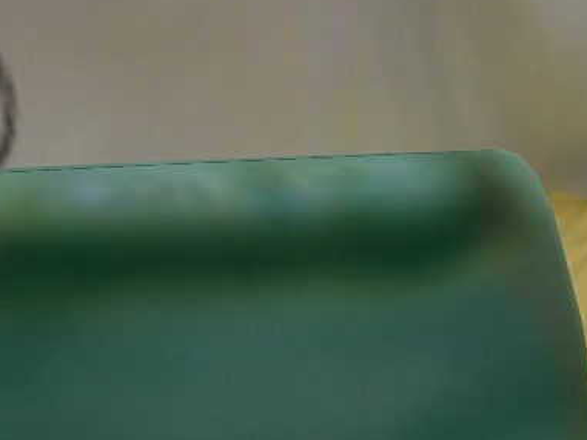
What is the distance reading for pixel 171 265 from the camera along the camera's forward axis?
81 millimetres

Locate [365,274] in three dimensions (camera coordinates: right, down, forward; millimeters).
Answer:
(5, 3, 83)

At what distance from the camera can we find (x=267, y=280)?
82 millimetres

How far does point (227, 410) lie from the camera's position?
0.084 metres

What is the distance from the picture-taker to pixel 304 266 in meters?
0.082

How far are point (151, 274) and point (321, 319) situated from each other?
0.037 feet

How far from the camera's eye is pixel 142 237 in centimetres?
8.0

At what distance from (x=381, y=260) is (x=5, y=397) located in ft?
0.084

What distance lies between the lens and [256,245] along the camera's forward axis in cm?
8.1

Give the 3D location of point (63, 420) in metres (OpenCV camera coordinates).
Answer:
(-0.015, 0.013, 0.083)

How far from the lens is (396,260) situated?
83mm

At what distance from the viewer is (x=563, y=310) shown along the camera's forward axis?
0.087m

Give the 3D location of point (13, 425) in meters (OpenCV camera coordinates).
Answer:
(-0.018, 0.013, 0.083)

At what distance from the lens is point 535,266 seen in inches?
3.36
